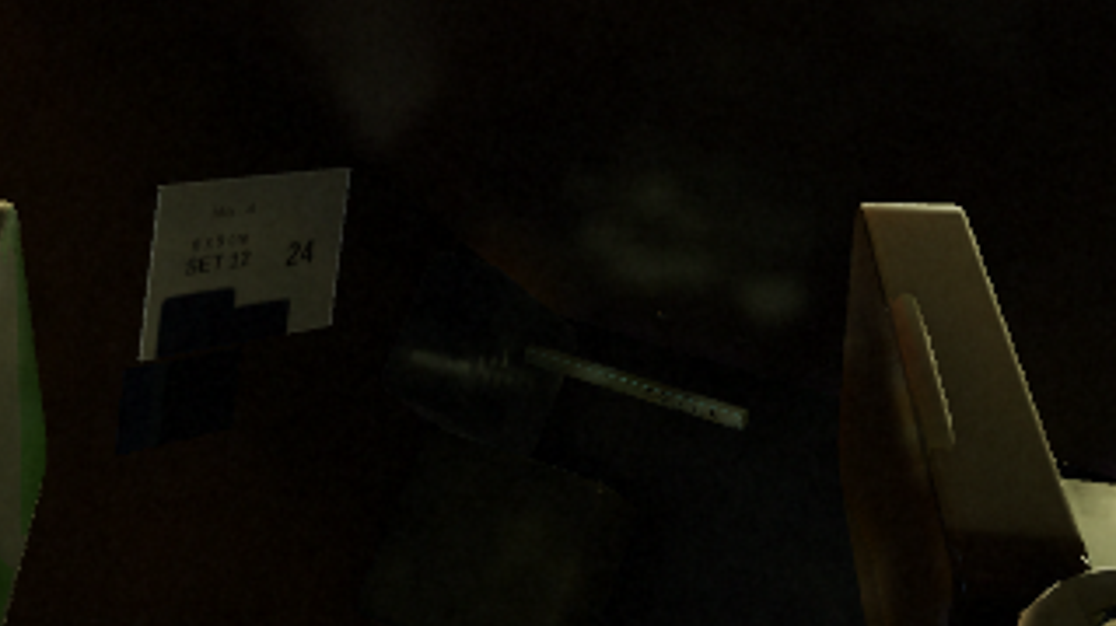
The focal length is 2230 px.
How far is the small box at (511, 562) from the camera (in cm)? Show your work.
Real span ≈ 8.0 cm
Endpoints: (392, 515), (607, 601)
Span in the image = √((607 − 392)² + (601 − 515)²) = 232 px
Depth = focal length × real span ÷ span in the image = 2230 × 8.0 ÷ 232 = 76.9 cm
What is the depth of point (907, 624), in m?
0.123
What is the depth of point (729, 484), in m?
0.764
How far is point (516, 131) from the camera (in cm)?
61.4
